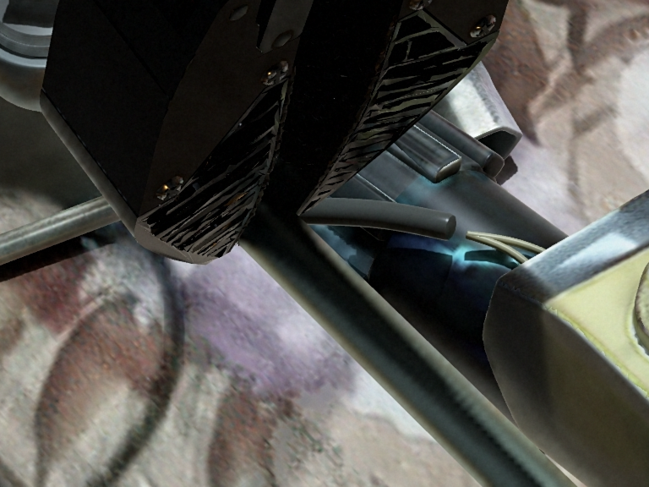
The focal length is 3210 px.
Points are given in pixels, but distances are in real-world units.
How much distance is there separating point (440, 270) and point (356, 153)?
0.333 ft

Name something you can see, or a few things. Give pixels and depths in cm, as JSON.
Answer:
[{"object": "dark grey power cord", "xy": [414, 218], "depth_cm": 60.7}]

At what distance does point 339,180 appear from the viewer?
0.525 m

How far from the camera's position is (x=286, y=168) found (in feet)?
1.721

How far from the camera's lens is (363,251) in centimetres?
62.2

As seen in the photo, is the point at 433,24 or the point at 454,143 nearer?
the point at 433,24

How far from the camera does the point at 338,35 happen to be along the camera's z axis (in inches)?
19.37

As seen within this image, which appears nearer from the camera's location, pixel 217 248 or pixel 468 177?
pixel 217 248

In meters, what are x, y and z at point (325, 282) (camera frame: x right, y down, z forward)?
(0.000, 0.006, 0.512)

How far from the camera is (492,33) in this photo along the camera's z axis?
19.82 inches

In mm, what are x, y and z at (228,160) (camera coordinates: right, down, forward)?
(-14, -12, 479)

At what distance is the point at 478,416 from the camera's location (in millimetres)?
492

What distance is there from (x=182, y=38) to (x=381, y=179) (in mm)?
182

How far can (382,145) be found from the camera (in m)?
0.521

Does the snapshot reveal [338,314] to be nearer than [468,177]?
Yes

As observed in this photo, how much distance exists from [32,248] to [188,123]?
362mm

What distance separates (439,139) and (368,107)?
0.140 meters

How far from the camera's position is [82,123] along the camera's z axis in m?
0.478
